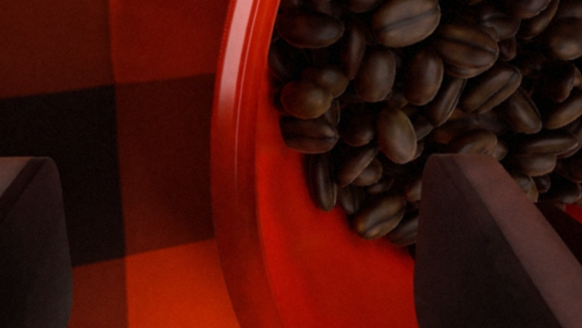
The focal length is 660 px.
The spot at (94, 294) is at a depth of six inches.
The nearer to the camera, of the spot at (19, 42) and the spot at (137, 239), is the spot at (19, 42).
The spot at (177, 242) has a depth from the camera of six inches.
The depth at the spot at (123, 150) is five inches.
